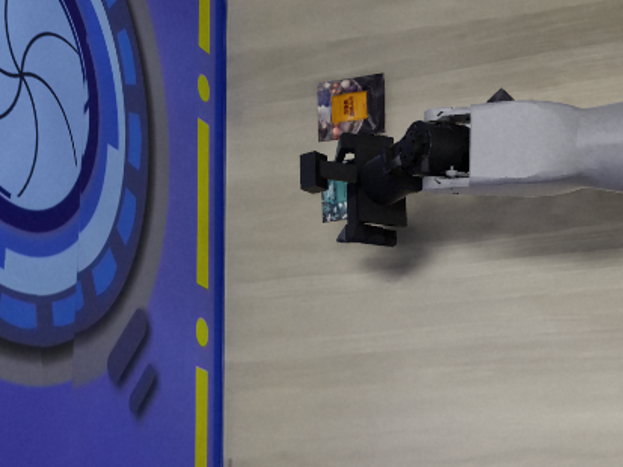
Query: i need the depth for the packet near [367, 94]
Use m.
Result: About 2.06 metres from the camera.
Query: More than 1 metre between the camera and pixel [260, 314]? (Y/N)
Result: Y
Query: In this image, is pixel [293, 237] over 1.4 metres away from the camera? (Y/N)
Result: Y
Query: Checking: how far is pixel [278, 107] from my camera right now, in m?
Result: About 2.11 metres.
Query: how far is it pixel [293, 237] to pixel [580, 62]
Use m.
Result: Roughly 0.42 metres in a straight line.
Query: Give me the range from the camera to pixel [580, 62]. Use m.
Result: Looks like 1.98 metres.
Query: Pixel [596, 267] — depth, in m?
Result: It's about 1.90 metres away.
